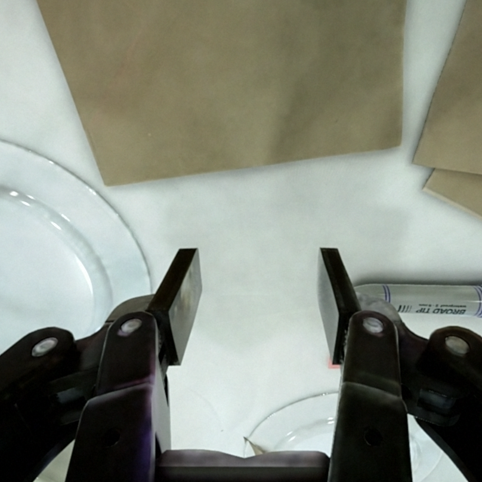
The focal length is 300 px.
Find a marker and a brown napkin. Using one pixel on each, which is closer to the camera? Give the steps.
Marker: at (404, 302), depth ≈ 18.9 cm
Brown napkin: at (249, 30), depth ≈ 13.9 cm
Depths: 13.9 < 18.9
Answer: brown napkin
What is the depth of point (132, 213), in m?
0.180
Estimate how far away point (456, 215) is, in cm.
18.3
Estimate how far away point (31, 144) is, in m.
0.163
